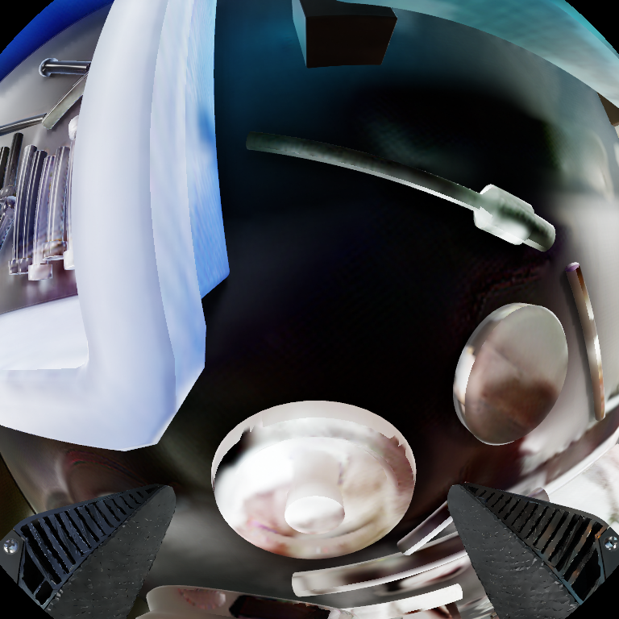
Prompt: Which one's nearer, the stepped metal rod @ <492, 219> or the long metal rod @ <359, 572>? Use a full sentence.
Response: Checking the stepped metal rod @ <492, 219> against the long metal rod @ <359, 572>, the one with less depth is the stepped metal rod.

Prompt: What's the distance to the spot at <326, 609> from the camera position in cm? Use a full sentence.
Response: In camera coordinates, the spot at <326, 609> has a depth of 9.5 cm.

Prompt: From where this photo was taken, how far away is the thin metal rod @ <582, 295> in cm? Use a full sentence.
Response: As far as I can tell, the thin metal rod @ <582, 295> is 7.9 cm from the camera.

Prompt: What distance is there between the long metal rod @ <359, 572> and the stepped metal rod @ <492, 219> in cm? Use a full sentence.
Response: The vector from the long metal rod @ <359, 572> to the stepped metal rod @ <492, 219> has a length of 16.4 cm.

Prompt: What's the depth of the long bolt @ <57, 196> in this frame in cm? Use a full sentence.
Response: From where the picture was taken, the long bolt @ <57, 196> is about 6.7 cm away.

